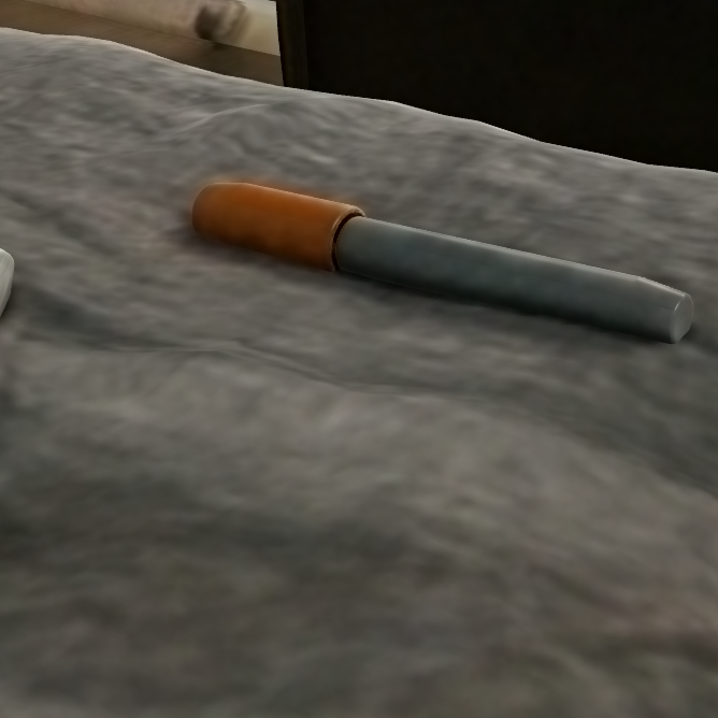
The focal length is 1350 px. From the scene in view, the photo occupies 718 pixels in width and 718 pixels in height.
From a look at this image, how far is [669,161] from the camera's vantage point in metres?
1.459

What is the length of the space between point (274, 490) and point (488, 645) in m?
0.065

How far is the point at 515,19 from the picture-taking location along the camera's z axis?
58.42 inches

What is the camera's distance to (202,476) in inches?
10.23

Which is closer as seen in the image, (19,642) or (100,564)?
(19,642)

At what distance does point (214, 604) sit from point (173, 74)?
0.322 m

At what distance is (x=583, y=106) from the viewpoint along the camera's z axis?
148.5 centimetres

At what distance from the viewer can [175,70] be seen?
1.664ft

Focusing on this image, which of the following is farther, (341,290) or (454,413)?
(341,290)

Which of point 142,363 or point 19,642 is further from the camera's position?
point 142,363

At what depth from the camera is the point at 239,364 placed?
0.291 m

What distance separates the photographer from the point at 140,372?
0.294 m

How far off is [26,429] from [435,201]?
0.516ft

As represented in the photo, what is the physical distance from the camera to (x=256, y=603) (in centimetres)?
21.5

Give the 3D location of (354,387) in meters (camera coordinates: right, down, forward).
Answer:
(-0.001, 0.006, 0.285)

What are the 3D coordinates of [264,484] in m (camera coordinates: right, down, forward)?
(-0.018, 0.024, 0.257)

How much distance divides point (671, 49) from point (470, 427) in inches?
48.17
